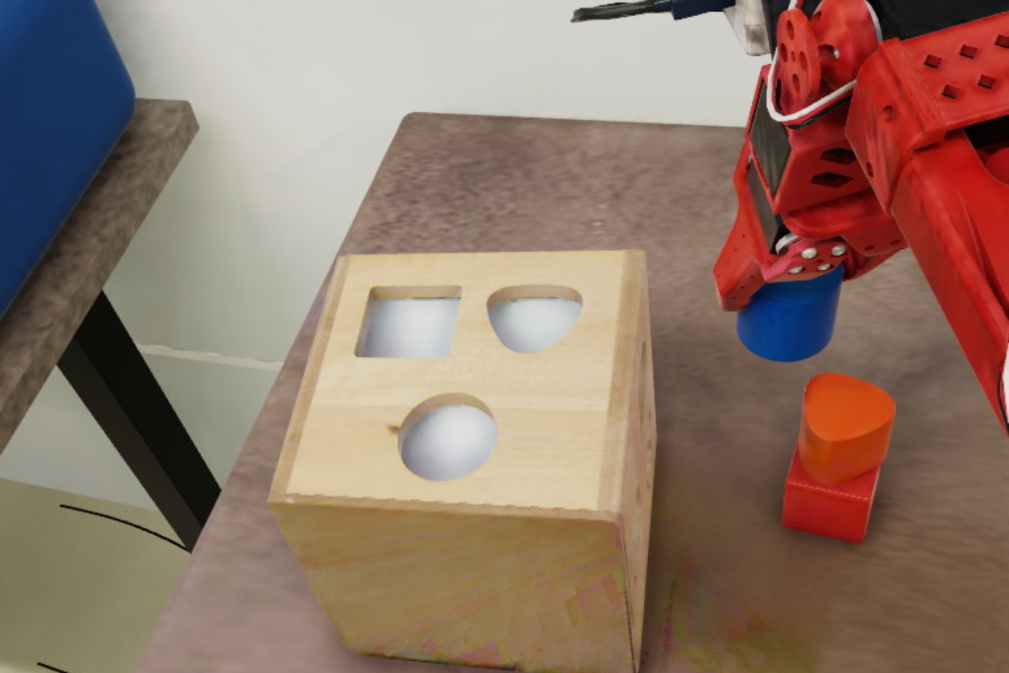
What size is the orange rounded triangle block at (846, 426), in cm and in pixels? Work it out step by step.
True size ≈ 4.8 cm
Edges: (841, 483), (852, 377)
Size in the image = √((852 − 841)² + (483 − 377)²) = 107 px
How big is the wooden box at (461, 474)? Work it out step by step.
True size ≈ 19.1 cm
Edges: (447, 665), (478, 253)
Size in the image = √((478 − 447)² + (665 − 253)²) = 413 px
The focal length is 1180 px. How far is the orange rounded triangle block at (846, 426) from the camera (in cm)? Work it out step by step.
Distance from the camera = focal length × true size / size in the image = 1180 × 4.8 / 107 = 52.9 cm
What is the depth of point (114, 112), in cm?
83.5
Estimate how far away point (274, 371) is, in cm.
120.1
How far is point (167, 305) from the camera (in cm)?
117.3
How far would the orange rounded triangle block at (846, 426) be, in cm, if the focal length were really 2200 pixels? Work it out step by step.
Distance from the camera = focal length × true size / size in the image = 2200 × 4.8 / 107 = 98.7 cm
